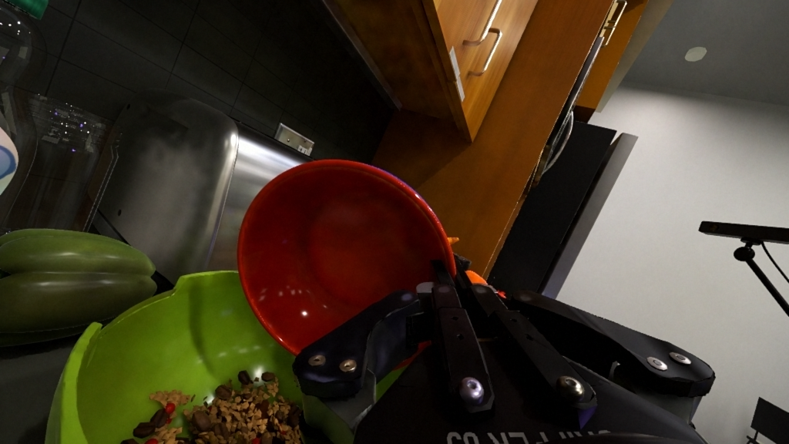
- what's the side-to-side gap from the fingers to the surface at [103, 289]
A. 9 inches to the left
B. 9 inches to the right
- A.
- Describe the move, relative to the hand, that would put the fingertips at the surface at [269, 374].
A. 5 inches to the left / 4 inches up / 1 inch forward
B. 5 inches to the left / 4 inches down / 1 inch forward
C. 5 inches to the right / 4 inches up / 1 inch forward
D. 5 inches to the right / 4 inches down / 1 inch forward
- B.
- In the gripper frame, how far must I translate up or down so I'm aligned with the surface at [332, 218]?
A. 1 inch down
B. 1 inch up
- B.
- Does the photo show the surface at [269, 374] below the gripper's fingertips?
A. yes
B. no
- A.
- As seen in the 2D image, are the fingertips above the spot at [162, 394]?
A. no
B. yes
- B.
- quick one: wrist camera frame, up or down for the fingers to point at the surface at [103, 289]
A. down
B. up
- A.
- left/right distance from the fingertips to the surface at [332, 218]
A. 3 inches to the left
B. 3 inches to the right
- A.
